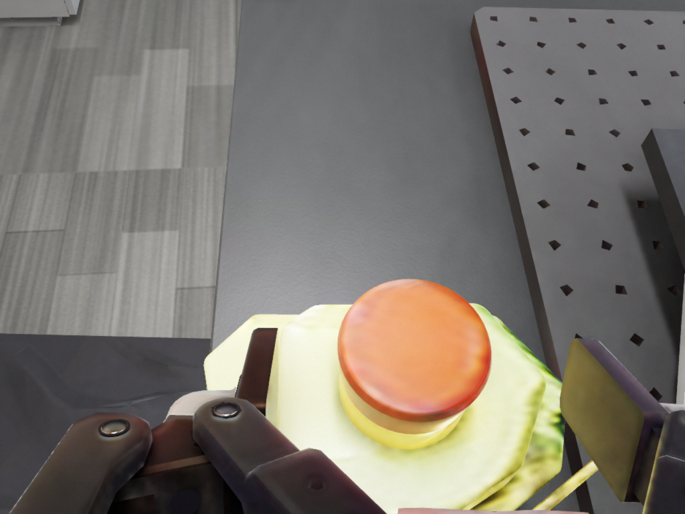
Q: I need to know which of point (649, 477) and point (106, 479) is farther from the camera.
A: point (649, 477)
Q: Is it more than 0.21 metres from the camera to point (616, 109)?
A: yes
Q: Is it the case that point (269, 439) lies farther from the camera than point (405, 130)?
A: no
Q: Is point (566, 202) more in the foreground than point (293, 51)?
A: yes
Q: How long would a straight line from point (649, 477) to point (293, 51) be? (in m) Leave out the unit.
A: 0.335
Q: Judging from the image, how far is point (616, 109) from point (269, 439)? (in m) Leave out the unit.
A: 0.327
